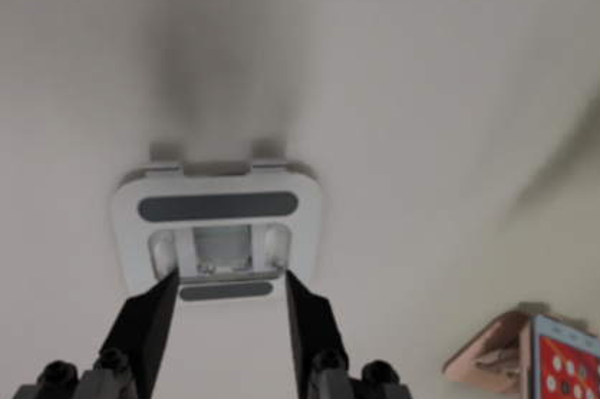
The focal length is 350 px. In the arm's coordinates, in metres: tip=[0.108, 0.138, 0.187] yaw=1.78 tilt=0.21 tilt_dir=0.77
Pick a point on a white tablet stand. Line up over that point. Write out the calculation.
White tablet stand: pixel (238, 217)
Where the gripper would land: (224, 186)
Offset right in the picture ≈ 0.010 m
Offset up in the picture ≈ -0.025 m
Picture right, in the arm's axes = (cos(yaw), sin(yaw)) = (cos(1.78), sin(1.78)) = (-0.208, 0.978)
Picture up, in the arm's axes = (-sin(yaw), cos(yaw)) = (-0.978, -0.208)
Move = offset right × picture right + offset up × picture up = 0.010 × (-0.208, 0.978) + (-0.025) × (-0.978, -0.208) = (0.022, 0.015) m
Target = tip + move = (0.108, 0.138) + (0.022, 0.015) = (0.130, 0.153) m
Distance to move = √(0.022² + 0.015²) = 0.027 m
Lined up to begin with (within 0.02 m)? 0.027 ≥ 0.02, so no
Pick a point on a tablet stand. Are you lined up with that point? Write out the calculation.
Tablet stand: pixel (500, 371)
Where the gripper would land: (224, 186)
Offset right in the picture ≈ 0.314 m
Offset up in the picture ≈ -0.256 m
Picture right, in the arm's axes = (cos(yaw), sin(yaw)) = (cos(1.78), sin(1.78)) = (-0.208, 0.978)
Picture up, in the arm's axes = (-sin(yaw), cos(yaw)) = (-0.978, -0.208)
Move = offset right × picture right + offset up × picture up = 0.314 × (-0.208, 0.978) + (-0.256) × (-0.978, -0.208) = (0.185, 0.360) m
Target = tip + move = (0.108, 0.138) + (0.185, 0.360) = (0.293, 0.498) m
Distance to move = √(0.185² + 0.360²) = 0.405 m
Lined up (within 0.02 m)? 0.405 ≥ 0.02, so no
